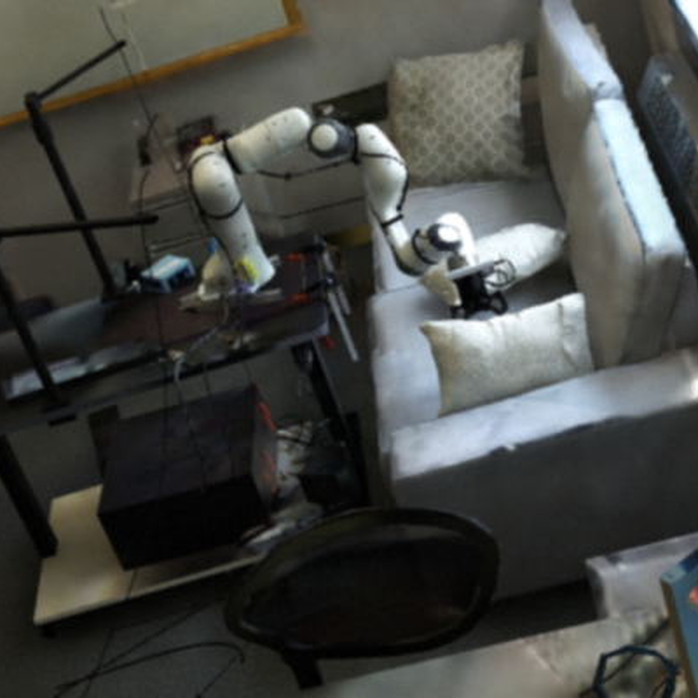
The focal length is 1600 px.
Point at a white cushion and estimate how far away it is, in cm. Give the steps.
Location: (461, 353)
Endpoints: (436, 369), (588, 339)
Apparent span = sqrt((588 - 436)**2 + (369 - 339)**2) = 155 px
Real span ~ 39.7 cm
Distance from the camera = focal length * real span / apparent span = 1600 * 39.7 / 155 = 409.8 cm
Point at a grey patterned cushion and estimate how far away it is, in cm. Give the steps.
Location: (454, 140)
Endpoints: (389, 122), (519, 109)
Apparent span = sqrt((519 - 389)**2 + (122 - 109)**2) = 131 px
Real span ~ 45.5 cm
Distance from the camera = focal length * real span / apparent span = 1600 * 45.5 / 131 = 555.7 cm
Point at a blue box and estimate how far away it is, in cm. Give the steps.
Location: (175, 273)
Endpoints: (147, 287), (188, 258)
Apparent span = sqrt((188 - 147)**2 + (287 - 258)**2) = 50 px
Real span ~ 15.0 cm
Distance from the camera = focal length * real span / apparent span = 1600 * 15.0 / 50 = 480.0 cm
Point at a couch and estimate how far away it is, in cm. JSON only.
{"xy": [616, 259], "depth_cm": 406.0}
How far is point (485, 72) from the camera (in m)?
5.42
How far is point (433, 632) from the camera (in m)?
3.16
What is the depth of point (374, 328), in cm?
483.3
